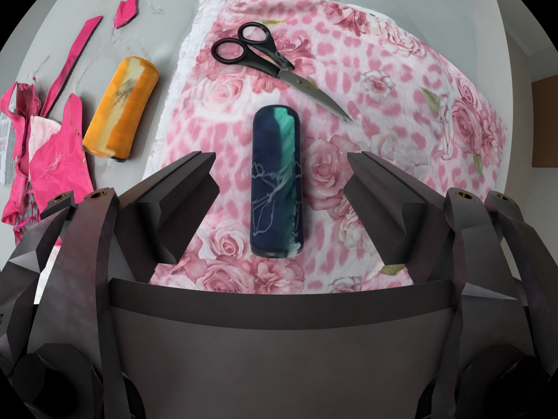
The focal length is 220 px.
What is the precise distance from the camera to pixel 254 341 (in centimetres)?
1.9

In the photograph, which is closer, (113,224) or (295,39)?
(113,224)

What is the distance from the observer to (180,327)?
20 millimetres

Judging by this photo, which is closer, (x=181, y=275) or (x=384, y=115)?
(x=384, y=115)

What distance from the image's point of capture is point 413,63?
0.16 meters

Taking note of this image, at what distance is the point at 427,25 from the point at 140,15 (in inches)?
13.54

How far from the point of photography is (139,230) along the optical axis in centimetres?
5.2

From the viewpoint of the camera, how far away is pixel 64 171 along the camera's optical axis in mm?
172

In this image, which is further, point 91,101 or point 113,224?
point 91,101

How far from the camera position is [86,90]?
167 millimetres

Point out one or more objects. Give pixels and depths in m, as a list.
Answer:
- bright pink fabric scrap [130,9]: 0.146 m
- black handled scissors [294,80]: 0.160 m
- dark navy cylinder [277,187]: 0.140 m
- large orange cylinder [130,80]: 0.132 m
- bright pink garment [42,142]: 0.168 m

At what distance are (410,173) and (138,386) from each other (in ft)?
0.70

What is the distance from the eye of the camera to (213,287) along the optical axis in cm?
18.7

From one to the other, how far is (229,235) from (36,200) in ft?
0.99

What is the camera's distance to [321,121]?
0.551ft

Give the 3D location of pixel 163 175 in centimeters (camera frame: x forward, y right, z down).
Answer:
(6.8, -4.0, -1.2)

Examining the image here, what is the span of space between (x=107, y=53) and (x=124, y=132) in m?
0.15

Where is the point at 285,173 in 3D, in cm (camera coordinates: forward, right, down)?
(14.1, 0.4, -2.3)
